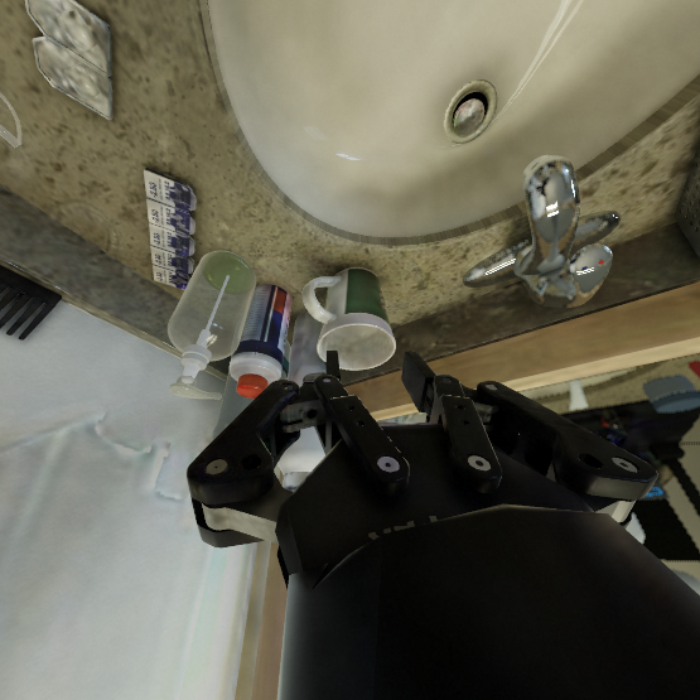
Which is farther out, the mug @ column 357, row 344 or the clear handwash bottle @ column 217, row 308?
the mug

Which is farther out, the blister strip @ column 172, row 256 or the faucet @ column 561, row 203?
the blister strip

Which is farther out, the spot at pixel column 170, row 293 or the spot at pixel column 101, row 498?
the spot at pixel column 170, row 293

